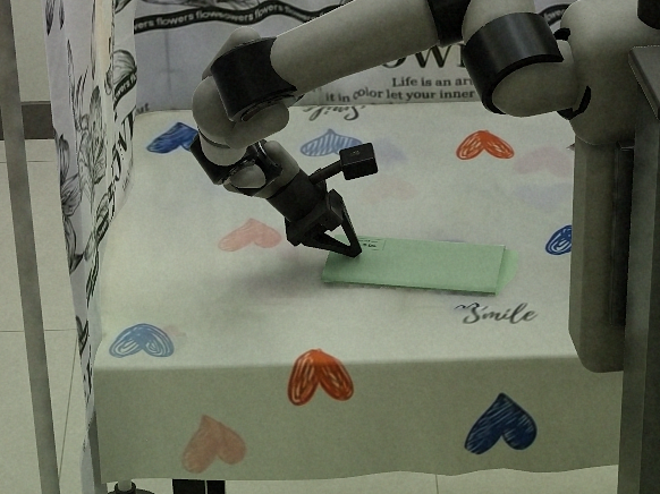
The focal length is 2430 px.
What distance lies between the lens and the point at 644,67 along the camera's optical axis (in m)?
2.383

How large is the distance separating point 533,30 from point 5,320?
1995 millimetres

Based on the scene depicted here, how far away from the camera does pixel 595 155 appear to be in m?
2.510

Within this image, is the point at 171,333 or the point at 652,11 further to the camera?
the point at 171,333

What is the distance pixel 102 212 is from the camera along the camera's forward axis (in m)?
2.888

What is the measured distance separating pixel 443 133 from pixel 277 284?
433 millimetres

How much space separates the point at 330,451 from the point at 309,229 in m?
0.268

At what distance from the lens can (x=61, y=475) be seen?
387.9 cm

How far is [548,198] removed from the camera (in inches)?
123.34

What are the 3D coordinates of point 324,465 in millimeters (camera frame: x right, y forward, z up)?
(-6, 2891, -260)

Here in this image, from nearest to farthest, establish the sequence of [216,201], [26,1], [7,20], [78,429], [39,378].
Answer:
[7,20] → [39,378] → [216,201] → [78,429] → [26,1]

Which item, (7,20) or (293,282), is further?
(293,282)

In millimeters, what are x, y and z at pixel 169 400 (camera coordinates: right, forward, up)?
(-188, 2849, -180)

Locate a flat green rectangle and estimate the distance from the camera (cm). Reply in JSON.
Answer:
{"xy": [464, 272], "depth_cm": 297.0}

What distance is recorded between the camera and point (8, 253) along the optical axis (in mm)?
4459

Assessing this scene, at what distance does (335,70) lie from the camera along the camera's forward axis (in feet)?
8.293

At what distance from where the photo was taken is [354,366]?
283.1 centimetres

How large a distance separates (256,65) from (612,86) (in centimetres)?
36.9
